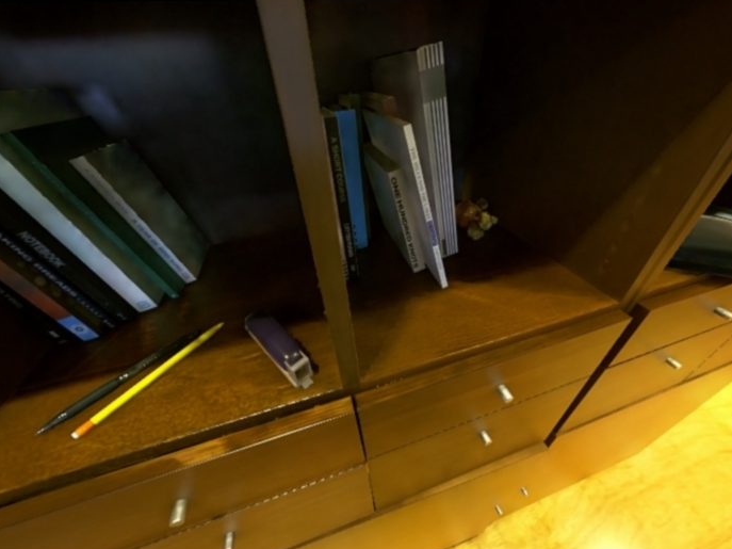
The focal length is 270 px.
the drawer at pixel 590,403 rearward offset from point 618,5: 9.0 in
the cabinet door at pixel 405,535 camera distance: 24.5 in
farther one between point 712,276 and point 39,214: Point 712,276
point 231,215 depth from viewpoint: 19.4 in
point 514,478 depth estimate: 23.0 in
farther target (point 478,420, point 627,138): Point 478,420
